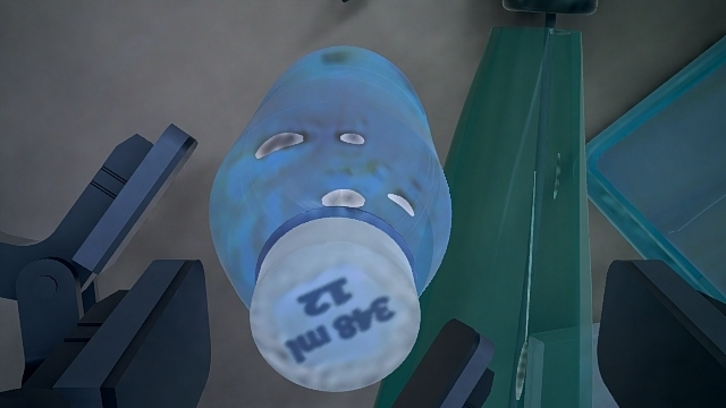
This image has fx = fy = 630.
Work out how much farther point x=724, y=25 lies from the camera than point x=613, y=275 does. (Unit: cm) A rough figure will do. Just the number.

12

Could you figure out which of point x=435, y=39 and point x=185, y=333 is farther away?

point x=435, y=39

what depth is point x=245, y=375 at
(Unit: cm) A rough figure will do. Just the number.

27

How far back from point x=61, y=152 is point x=327, y=406 along the optical axis? (Unit: cm) A rough figure will do. Just the number.

4

